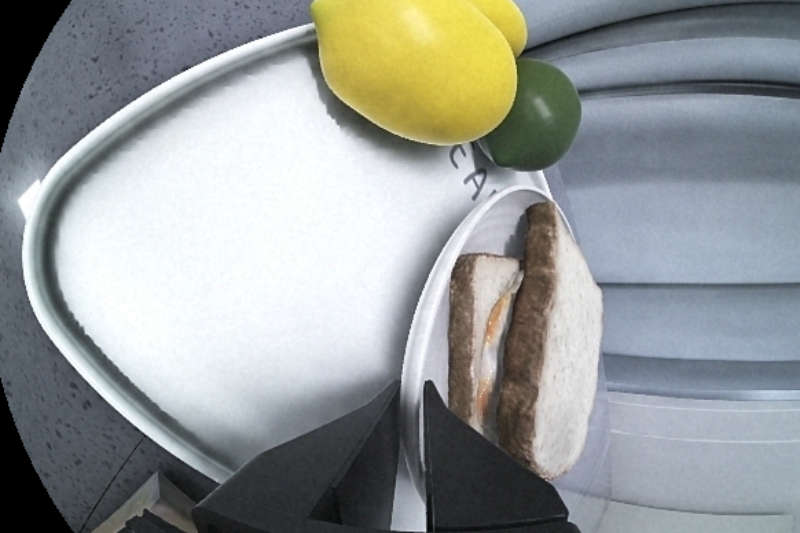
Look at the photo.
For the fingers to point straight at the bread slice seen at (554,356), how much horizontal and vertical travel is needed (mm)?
Right 61 millimetres, up 9 millimetres.
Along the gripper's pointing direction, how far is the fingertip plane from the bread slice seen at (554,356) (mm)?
About 18 millimetres.
